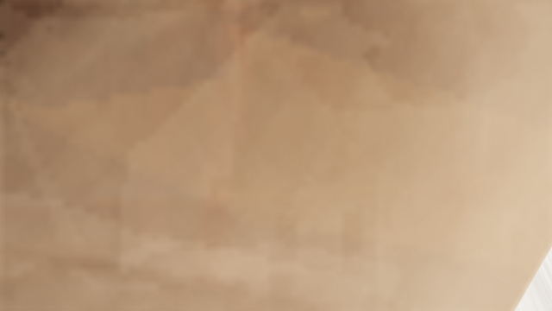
the point at (170, 171) camera depth ... 19.0 centimeters
estimated depth of the point at (325, 123) ... 17.8 centimeters
true distance the point at (170, 171) to the point at (398, 31) ... 8.3 centimeters
the point at (136, 214) depth from viewpoint ... 20.0 centimeters
